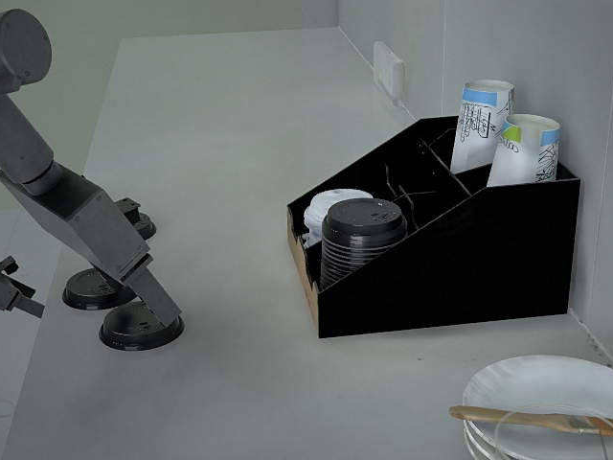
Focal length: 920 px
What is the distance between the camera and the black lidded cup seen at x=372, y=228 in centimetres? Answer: 94.2 cm.
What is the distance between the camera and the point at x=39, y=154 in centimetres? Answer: 83.8 cm.
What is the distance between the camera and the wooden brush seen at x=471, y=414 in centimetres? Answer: 72.6 cm.
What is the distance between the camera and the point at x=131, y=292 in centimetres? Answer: 106.6 cm.
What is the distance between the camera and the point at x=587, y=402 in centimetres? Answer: 78.0 cm.
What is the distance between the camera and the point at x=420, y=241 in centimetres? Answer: 94.0 cm.
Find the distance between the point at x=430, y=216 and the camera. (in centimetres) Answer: 106.9 cm.
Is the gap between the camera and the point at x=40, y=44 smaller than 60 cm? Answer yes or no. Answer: No.
